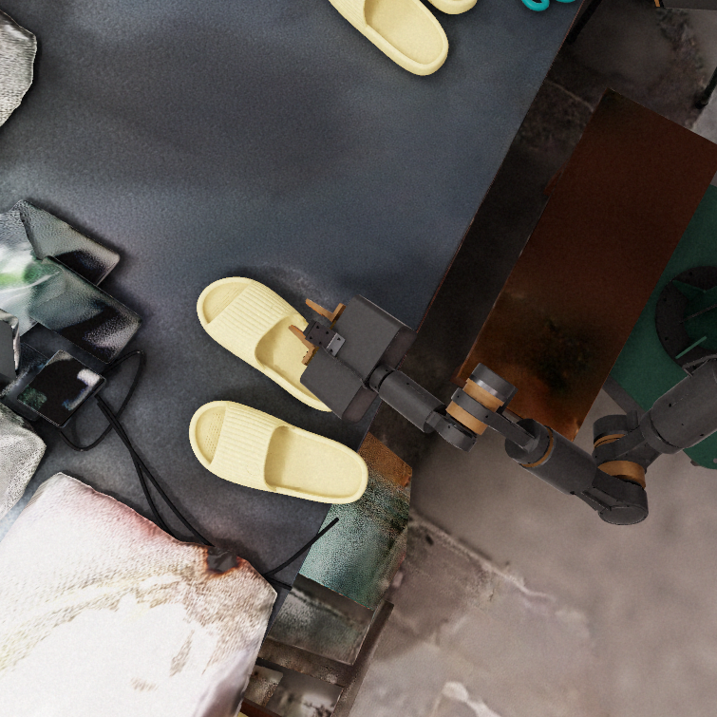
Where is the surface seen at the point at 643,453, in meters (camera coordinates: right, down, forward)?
(0.386, 0.129, 1.091)

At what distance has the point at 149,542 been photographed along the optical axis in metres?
1.08

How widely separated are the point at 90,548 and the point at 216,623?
19.6 centimetres

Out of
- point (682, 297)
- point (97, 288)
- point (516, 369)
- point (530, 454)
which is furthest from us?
point (682, 297)

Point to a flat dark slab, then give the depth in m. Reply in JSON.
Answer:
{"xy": [103, 317], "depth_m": 1.116}

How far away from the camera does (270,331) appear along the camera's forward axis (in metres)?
1.14

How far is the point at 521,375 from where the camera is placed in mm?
1536

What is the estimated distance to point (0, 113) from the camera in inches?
45.68

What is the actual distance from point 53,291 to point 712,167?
1292 mm

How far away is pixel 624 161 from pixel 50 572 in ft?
4.23

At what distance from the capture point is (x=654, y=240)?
1.60m

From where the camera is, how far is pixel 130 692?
103.7 cm

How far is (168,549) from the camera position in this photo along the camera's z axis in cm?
108.0

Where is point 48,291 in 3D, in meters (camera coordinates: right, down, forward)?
(-0.426, -0.093, 1.107)

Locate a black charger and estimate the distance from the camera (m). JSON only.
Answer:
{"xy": [67, 389], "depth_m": 1.085}

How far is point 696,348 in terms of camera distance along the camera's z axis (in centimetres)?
176.0

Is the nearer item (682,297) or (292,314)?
(292,314)

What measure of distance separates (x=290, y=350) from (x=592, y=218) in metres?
0.78

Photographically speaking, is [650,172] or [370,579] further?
[370,579]
